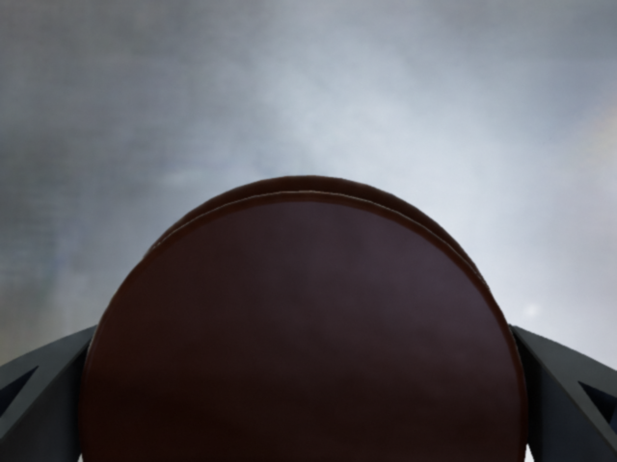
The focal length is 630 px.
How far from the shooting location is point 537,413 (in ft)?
0.34

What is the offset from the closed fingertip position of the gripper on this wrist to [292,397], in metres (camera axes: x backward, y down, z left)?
(0.021, 0.000, 0.002)

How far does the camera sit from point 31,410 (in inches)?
3.58

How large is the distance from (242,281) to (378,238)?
0.91 inches

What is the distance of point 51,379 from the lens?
0.10 meters

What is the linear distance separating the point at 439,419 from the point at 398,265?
26 millimetres

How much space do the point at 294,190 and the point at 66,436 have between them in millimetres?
59

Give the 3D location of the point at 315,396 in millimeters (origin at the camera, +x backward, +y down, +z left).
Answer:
(-101, 27, -1)

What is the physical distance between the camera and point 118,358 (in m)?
0.10

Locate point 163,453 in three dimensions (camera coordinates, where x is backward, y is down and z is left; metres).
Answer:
(-0.101, 0.036, 0.023)

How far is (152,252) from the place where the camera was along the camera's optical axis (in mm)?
102

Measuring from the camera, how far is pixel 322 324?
0.331ft

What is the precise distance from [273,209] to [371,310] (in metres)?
0.02

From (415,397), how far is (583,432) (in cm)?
2.5

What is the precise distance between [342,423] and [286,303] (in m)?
0.02

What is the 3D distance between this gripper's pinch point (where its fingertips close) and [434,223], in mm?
38

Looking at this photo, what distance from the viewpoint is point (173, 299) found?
0.332 feet

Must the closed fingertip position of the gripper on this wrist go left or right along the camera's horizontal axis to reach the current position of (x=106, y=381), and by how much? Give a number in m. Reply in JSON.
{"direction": "left", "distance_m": 0.032}

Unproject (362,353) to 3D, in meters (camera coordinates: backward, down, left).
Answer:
(-0.101, 0.020, -0.009)

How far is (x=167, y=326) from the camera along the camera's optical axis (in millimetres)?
101

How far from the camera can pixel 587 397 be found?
0.09m
